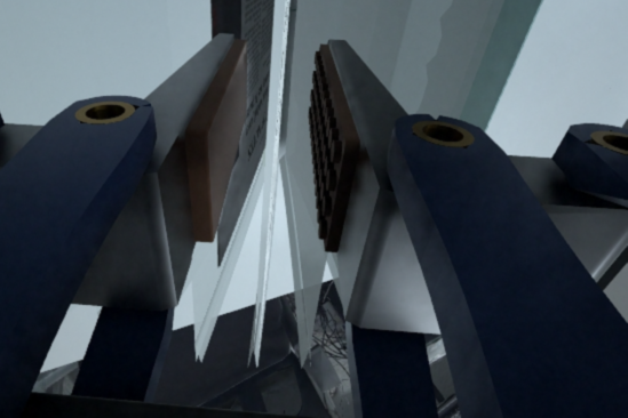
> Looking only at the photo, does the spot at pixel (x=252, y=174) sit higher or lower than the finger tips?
lower
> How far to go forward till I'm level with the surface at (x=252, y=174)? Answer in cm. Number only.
14.3
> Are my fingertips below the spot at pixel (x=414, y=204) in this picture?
no
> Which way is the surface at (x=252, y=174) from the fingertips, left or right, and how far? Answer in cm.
2.2 left
